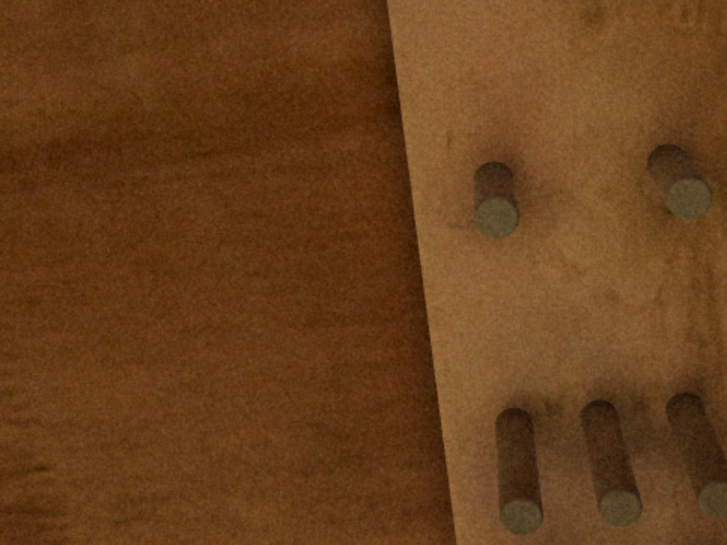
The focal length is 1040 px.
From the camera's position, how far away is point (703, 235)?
15.8cm

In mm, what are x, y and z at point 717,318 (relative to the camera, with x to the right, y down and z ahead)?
(56, 7, 163)

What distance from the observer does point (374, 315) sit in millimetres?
181

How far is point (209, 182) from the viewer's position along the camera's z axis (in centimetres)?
17.5

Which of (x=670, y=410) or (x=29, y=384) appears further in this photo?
(x=29, y=384)

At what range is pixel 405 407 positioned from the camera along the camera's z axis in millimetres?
188

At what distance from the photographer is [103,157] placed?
0.175m

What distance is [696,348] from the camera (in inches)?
6.51

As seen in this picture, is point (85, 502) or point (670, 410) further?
point (85, 502)

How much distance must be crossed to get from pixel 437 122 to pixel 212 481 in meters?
0.083

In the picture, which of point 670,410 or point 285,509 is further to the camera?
point 285,509

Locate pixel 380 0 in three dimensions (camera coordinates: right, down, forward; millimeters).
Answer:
(3, -42, 160)

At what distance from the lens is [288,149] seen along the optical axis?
17.1 cm

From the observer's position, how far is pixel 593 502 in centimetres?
17.8

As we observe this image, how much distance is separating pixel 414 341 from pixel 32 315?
0.066 meters

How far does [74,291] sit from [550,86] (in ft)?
0.293

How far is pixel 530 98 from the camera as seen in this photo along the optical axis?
5.99 inches

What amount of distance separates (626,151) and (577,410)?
4.5 centimetres

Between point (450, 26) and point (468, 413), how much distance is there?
64 mm

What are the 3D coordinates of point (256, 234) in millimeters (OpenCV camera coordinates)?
(-18, -7, 178)

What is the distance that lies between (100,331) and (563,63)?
93 millimetres
